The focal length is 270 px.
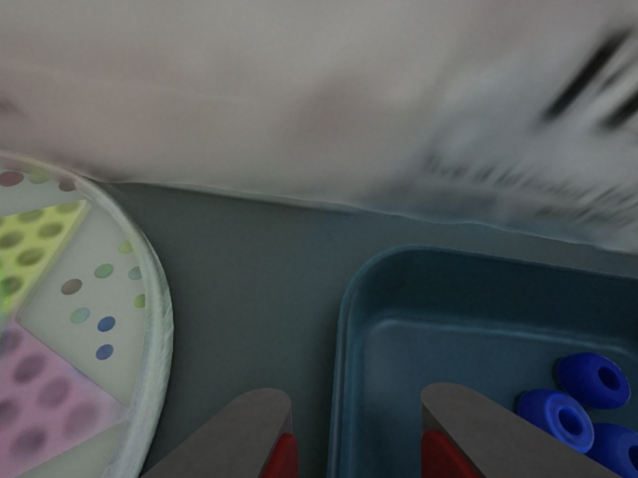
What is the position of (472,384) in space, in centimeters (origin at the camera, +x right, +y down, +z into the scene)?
(8.7, 8.2, 14.4)

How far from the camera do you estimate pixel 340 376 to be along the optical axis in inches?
3.68

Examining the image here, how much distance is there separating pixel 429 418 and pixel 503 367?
0.11 metres

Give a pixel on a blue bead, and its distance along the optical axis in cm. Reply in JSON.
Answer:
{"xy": [594, 384], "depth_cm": 13.1}

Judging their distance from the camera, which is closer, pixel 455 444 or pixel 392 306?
pixel 455 444

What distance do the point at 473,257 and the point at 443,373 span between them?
7.0 centimetres

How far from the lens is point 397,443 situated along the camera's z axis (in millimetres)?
127

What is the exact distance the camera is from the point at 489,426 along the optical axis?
6.5 centimetres

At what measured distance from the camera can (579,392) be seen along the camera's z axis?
0.14 metres

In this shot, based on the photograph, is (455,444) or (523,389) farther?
(523,389)

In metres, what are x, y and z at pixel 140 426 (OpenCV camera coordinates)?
(-0.070, 0.075, 0.108)

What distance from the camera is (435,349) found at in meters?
0.15

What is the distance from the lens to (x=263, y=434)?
6.8 centimetres

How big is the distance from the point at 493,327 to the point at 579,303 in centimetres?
4.6

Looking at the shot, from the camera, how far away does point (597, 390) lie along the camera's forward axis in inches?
5.14

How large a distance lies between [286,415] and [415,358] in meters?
0.10

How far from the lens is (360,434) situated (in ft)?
0.42

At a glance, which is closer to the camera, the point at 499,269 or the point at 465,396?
the point at 465,396
